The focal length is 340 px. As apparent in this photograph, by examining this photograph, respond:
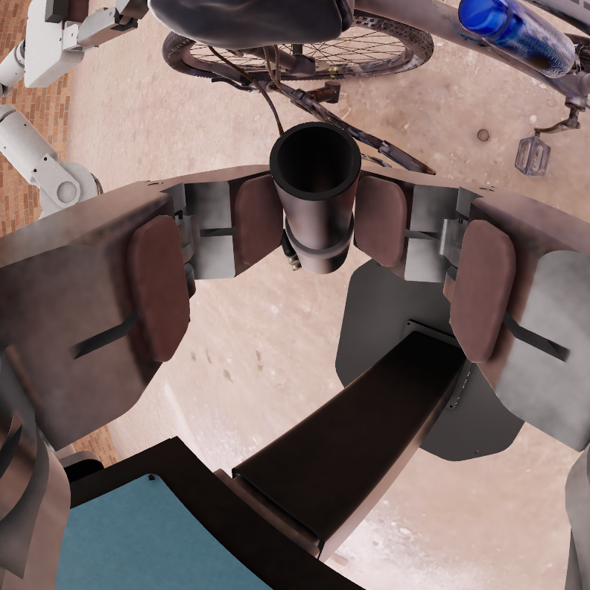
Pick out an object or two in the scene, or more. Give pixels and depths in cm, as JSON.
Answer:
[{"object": "bottle", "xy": [558, 59], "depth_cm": 24.4}, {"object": "dark stem extender tube", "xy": [333, 165], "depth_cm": 12.0}]

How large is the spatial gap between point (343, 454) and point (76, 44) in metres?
0.603

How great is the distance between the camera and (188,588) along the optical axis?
0.202 meters

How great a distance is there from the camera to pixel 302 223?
0.120m

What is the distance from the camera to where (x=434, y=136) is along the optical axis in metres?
0.805

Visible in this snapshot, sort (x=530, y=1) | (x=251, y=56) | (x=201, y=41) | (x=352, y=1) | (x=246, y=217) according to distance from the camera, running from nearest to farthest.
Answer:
(x=246, y=217)
(x=530, y=1)
(x=352, y=1)
(x=201, y=41)
(x=251, y=56)

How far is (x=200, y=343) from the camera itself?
1.949m

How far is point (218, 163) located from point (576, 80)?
1431 millimetres

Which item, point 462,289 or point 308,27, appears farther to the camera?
point 308,27

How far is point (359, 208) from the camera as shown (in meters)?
0.124

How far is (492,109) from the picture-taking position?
672 mm

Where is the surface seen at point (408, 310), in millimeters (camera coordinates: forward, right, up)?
(730, 257, -37)

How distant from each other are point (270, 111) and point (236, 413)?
160.3 centimetres

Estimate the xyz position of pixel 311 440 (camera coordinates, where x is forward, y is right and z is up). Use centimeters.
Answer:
(41.1, 1.9, -19.1)

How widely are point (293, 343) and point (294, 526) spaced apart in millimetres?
1101

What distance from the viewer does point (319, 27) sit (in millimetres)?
265

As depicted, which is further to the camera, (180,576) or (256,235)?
(180,576)

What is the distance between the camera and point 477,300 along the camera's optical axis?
6.4 centimetres
